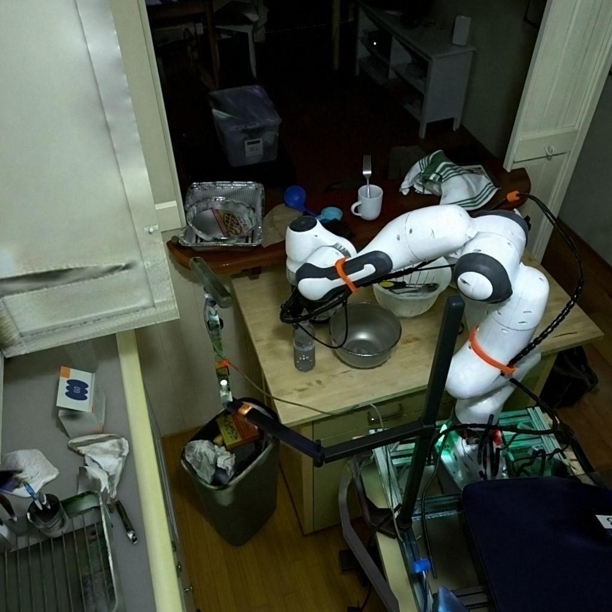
> Distance from camera: which is greater, the round foil pan at column 238, row 223 or the dish rack at column 42, row 513?
the round foil pan
> How far is the green striped towel at column 464, row 195 from where the picture was taken in metres?
2.04 m
> The clear plastic container at column 247, row 134 is how far from the camera in metres?
3.31 m
> Determine whether the point at column 37, row 254 or the point at column 295, row 495 is closer to the camera.
the point at column 37, row 254
> So how far away from us is the point at column 419, row 532 in this picture in metres?
1.51 m
> How far does the point at column 236, row 293 lie from the point of view of this shot in metres?
2.04 m
> Let me know whether the point at column 396, row 294 is farther from the camera than 1 m. True or false?
true
> What depth would a depth sensor at the camera report for the point at column 168, row 352 in metres?
2.35 m
